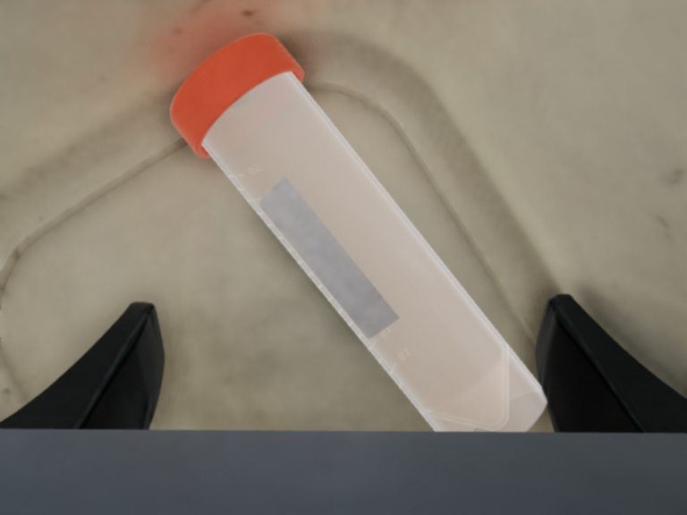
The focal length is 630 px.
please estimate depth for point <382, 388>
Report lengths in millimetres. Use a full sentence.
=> The distance from the camera to point <382, 388> comes out to 176 mm.
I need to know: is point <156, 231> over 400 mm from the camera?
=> No
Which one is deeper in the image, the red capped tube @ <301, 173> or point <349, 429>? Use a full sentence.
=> Measured from the camera, the farther of point <349, 429> and the red capped tube @ <301, 173> is point <349, 429>.
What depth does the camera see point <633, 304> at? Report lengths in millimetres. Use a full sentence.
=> Point <633, 304> appears at a camera distance of 131 mm.
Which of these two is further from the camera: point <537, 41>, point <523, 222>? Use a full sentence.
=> Measured from the camera, the farther of point <537, 41> and point <523, 222> is point <523, 222>.
